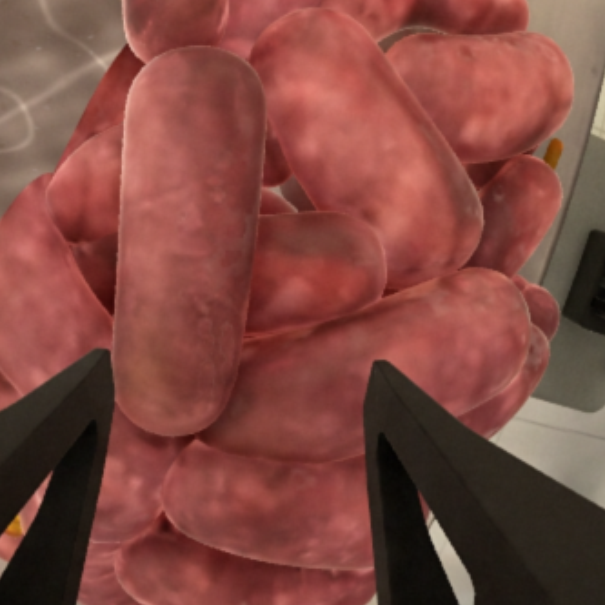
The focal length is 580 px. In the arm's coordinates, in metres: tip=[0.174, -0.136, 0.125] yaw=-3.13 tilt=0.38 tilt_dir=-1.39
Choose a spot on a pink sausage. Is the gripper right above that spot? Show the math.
Pink sausage: at (171, 229)
Going straight down, the gripper lands at: (255, 319)
Gap right in the picture ≈ -0.021 m
Gap up in the picture ≈ 0.026 m
Picture right, in the arm's axes = (cos(yaw), sin(yaw)) = (cos(-3.13), sin(-3.13)) = (-1.000, -0.012)
Picture up, in the arm's axes = (-sin(yaw), cos(yaw)) = (0.012, -1.000)
Move = gap right × picture right + gap up × picture up = -0.021 × (-1.000, -0.012) + 0.026 × (0.012, -1.000) = (0.021, -0.026) m
Goal = tip + move = (0.174, -0.136) + (0.021, -0.026) = (0.195, -0.162) m
Distance to move = √(0.021² + (-0.026)²) = 0.033 m
Lined up (within 0.02 m)? 0.033 ≥ 0.02, so no
